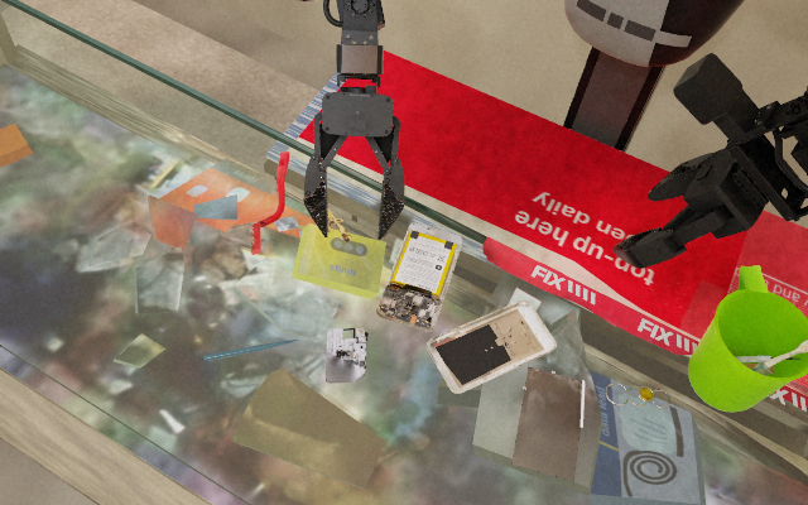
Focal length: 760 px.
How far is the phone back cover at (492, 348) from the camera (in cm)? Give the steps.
Real size ≈ 8.0 cm
Endpoints: (478, 318), (504, 373)
Size in pixels = √((504 − 478)² + (373 − 318)²) = 61 px
Distance = focal length × real size / size in pixels = 760 × 8.0 / 61 = 99.7 cm
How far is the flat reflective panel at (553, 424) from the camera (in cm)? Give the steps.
Real size ≈ 7.5 cm
Endpoints: (518, 418), (580, 429)
Size in pixels = √((580 − 518)² + (429 − 418)²) = 63 px
Distance = focal length × real size / size in pixels = 760 × 7.5 / 63 = 90.5 cm
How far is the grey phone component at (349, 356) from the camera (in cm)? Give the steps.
Real size ≈ 4.9 cm
Endpoints: (325, 356), (365, 356)
Size in pixels = 365 − 325 = 40 px
Distance = focal length × real size / size in pixels = 760 × 4.9 / 40 = 93.1 cm
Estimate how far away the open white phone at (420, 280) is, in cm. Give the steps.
Real size ≈ 7.7 cm
Endpoints: (391, 271), (446, 289)
Size in pixels = √((446 − 391)² + (289 − 271)²) = 58 px
Distance = focal length × real size / size in pixels = 760 × 7.7 / 58 = 100.9 cm
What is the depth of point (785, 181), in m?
0.737
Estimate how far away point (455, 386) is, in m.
0.934
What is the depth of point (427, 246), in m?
1.038
